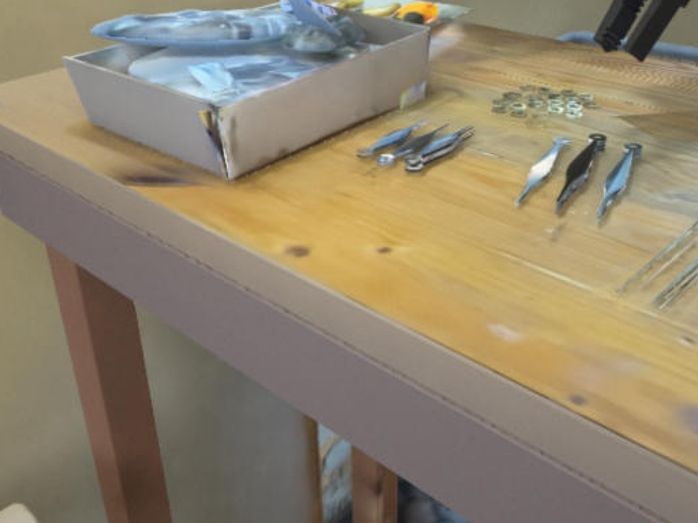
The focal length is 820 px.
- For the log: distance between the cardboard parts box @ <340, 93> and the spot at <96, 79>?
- approximately 15.5 centimetres
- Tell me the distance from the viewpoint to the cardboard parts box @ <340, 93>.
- approximately 51.7 centimetres
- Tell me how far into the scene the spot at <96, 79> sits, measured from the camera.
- approximately 51.5 centimetres
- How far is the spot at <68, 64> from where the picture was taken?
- approximately 52.8 centimetres
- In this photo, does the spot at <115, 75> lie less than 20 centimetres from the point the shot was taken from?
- no
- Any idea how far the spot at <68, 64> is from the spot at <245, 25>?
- approximately 11.9 centimetres
